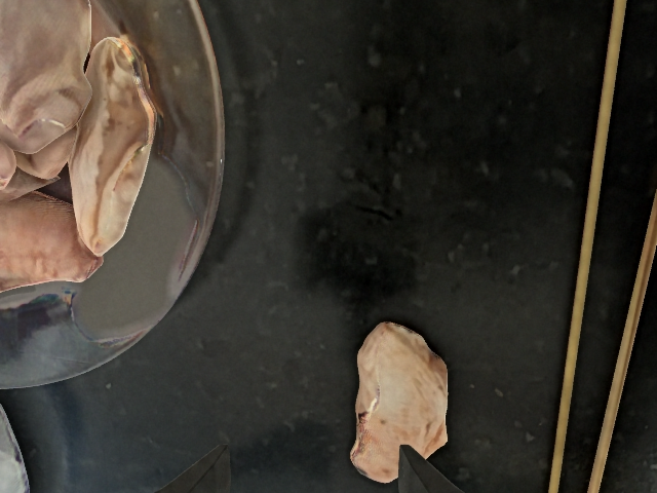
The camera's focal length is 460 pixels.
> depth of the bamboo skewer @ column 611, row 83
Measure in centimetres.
17.7 cm.
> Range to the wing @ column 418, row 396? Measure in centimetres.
20.6 cm.
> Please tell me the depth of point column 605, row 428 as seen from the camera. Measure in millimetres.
214 mm.
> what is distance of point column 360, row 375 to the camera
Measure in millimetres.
216 mm.
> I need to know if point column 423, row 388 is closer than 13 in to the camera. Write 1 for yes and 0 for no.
1
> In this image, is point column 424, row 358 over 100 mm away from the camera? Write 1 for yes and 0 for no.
1
